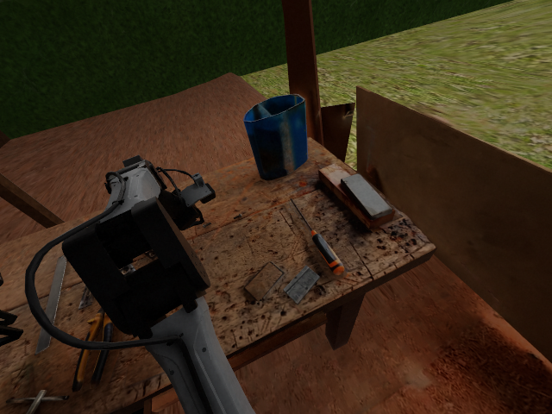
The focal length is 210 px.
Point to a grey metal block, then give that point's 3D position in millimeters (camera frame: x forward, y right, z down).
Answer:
[297, 291], at (484, 50, 192)

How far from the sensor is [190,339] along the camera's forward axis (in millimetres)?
217

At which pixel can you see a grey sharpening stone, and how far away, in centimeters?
(376,209), 55.0 centimeters

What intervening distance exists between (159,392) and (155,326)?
0.321 meters

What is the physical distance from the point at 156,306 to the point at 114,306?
0.122 feet

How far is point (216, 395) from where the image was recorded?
0.677 ft

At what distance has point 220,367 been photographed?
0.715ft

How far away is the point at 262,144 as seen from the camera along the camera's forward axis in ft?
2.238

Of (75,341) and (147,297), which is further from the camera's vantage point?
(147,297)

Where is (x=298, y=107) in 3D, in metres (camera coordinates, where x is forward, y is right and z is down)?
(0.677, 0.073, -0.317)

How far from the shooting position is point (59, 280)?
23.99 inches

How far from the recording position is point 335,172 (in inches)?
27.90

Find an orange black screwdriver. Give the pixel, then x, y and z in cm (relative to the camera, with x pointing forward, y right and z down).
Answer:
(335, 265), at (48.8, 13.8, 13.4)

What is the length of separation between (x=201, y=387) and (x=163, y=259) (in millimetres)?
128

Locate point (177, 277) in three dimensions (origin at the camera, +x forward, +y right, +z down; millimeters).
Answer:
(229, -106, 76)

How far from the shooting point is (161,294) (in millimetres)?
224

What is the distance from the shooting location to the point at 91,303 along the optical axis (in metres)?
0.549

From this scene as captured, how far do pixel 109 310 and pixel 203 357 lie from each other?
104 millimetres

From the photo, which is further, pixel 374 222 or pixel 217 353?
pixel 374 222

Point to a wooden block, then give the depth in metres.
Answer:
(335, 175), 0.697 metres

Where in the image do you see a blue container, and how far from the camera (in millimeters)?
[285, 136], 693 millimeters

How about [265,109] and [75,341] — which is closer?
[75,341]
